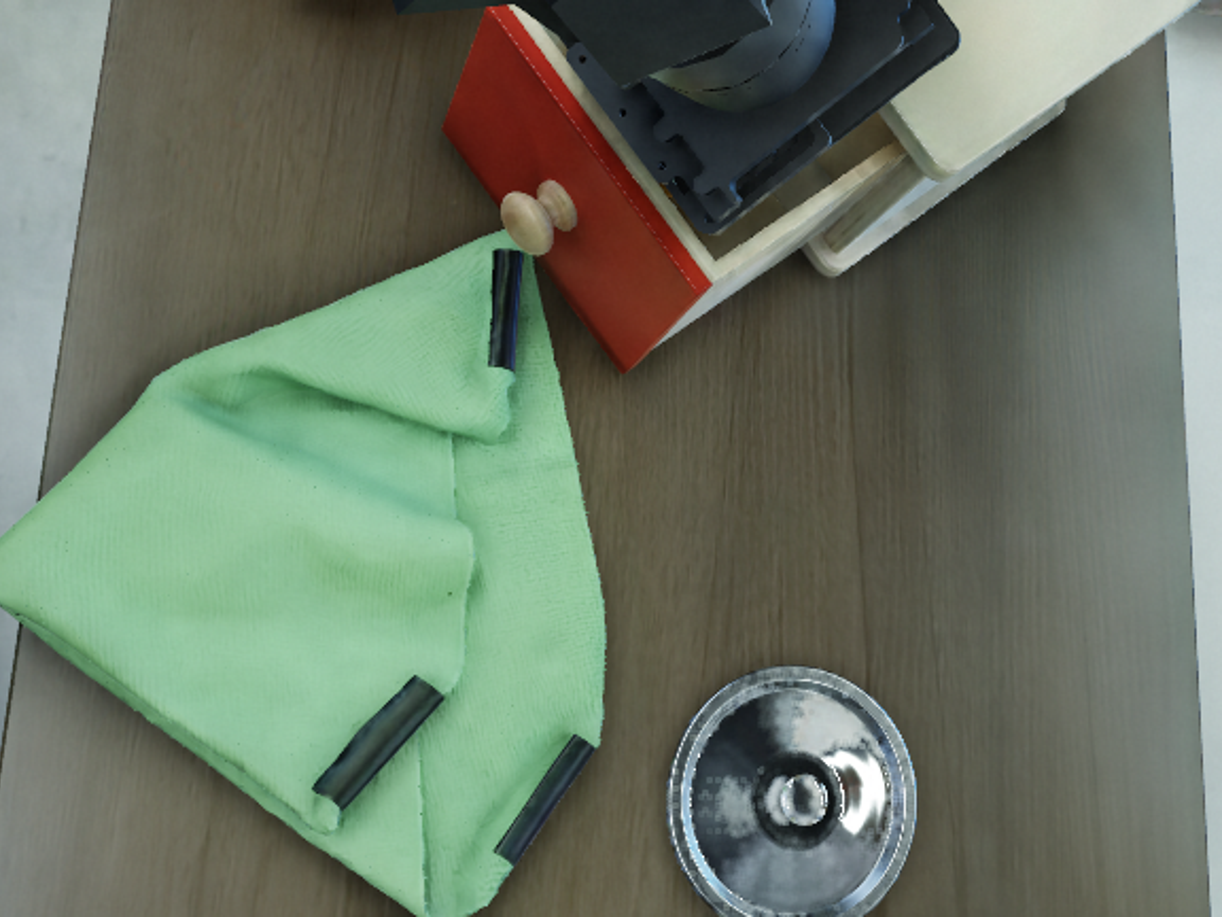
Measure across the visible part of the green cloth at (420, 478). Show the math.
Actual span ≈ 19.3 cm
Edges: (207, 761), (543, 315)
Span in the image = √((543 − 207)² + (761 − 315)²) = 558 px
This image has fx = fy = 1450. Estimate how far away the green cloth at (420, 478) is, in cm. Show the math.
Depth = focal length × actual span / span in the image = 1450 × 19.3 / 558 = 50.2 cm
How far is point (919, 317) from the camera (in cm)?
60.3
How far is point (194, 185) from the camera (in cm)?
50.7
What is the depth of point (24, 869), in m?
0.44
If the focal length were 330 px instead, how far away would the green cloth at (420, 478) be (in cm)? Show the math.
Depth = focal length × actual span / span in the image = 330 × 19.3 / 558 = 11.4 cm
